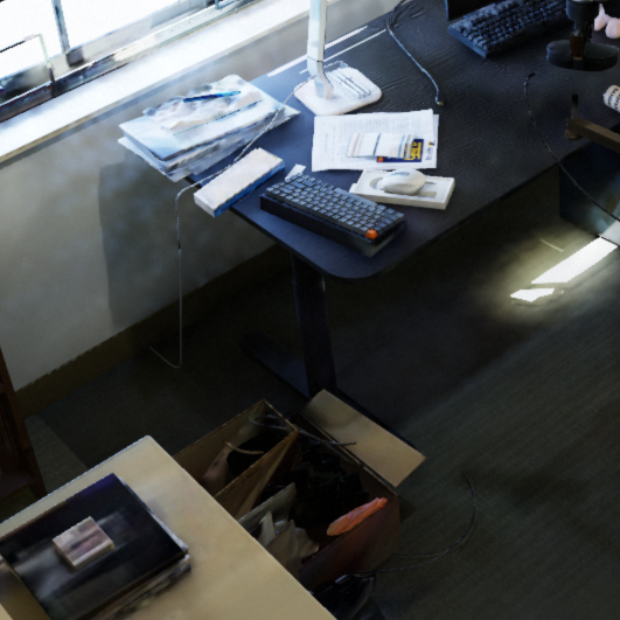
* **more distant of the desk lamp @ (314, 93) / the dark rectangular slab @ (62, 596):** The desk lamp
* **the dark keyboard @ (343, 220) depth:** 2.94 m
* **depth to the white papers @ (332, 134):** 3.27 m
